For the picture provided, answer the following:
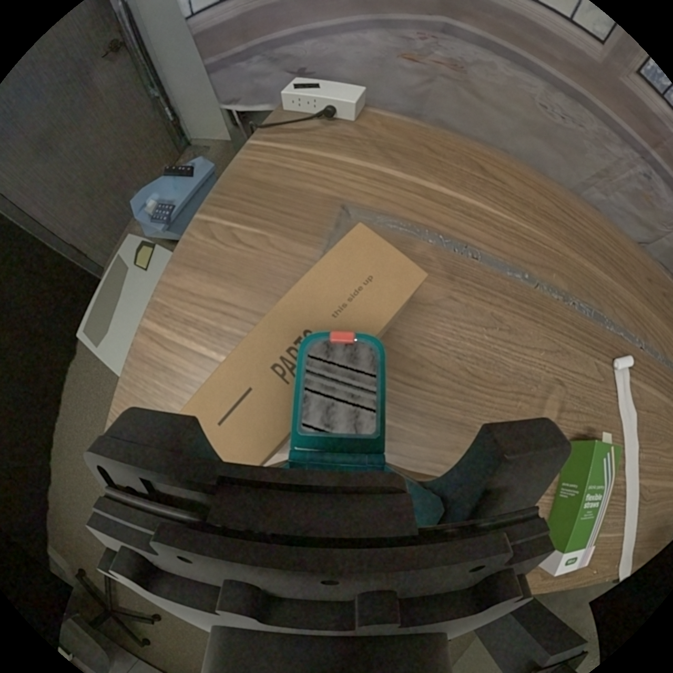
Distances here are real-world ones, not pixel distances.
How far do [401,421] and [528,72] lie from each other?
0.54 meters

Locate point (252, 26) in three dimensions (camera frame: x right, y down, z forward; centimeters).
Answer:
(-14.8, -54.5, 28.1)

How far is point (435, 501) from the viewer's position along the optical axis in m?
0.07

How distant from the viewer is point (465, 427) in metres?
0.31

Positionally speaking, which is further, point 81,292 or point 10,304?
point 81,292

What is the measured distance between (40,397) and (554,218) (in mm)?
2115

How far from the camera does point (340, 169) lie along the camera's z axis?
1.271 feet

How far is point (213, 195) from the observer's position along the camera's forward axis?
0.38 metres

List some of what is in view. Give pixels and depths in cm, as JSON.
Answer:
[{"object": "teal flip phone", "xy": [323, 403], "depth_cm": 15.2}, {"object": "white power strip box", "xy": [312, 98], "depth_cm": 38.5}]

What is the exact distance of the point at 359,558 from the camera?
2.7cm

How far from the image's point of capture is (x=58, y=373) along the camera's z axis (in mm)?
1071

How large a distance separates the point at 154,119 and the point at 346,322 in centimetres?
190.5

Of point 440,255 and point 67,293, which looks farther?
point 67,293

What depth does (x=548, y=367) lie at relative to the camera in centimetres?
32.5

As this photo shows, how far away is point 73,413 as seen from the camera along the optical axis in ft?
3.62

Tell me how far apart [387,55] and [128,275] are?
4.248ft

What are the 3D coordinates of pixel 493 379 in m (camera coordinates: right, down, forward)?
(0.196, 0.053, 0.322)

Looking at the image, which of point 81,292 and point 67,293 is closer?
point 67,293
